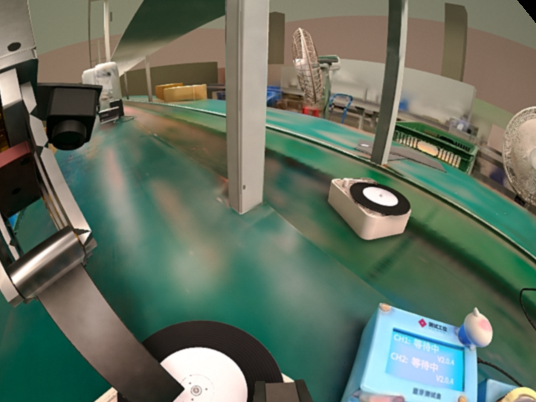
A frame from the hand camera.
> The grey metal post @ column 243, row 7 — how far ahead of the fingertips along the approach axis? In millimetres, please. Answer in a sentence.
The axial distance from the jaws to the grey metal post @ column 243, row 7 is 106 millimeters.
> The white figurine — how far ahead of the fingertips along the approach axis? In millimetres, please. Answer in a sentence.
The axial distance from the jaws to the white figurine is 22 millimeters.
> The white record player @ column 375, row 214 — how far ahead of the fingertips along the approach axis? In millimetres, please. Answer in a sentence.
The axial distance from the jaws to the white record player @ column 375, row 214 is 222 millimeters.
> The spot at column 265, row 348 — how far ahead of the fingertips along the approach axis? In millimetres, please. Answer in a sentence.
The axial distance from the jaws to the spot at column 265, row 348 is 50 millimeters.
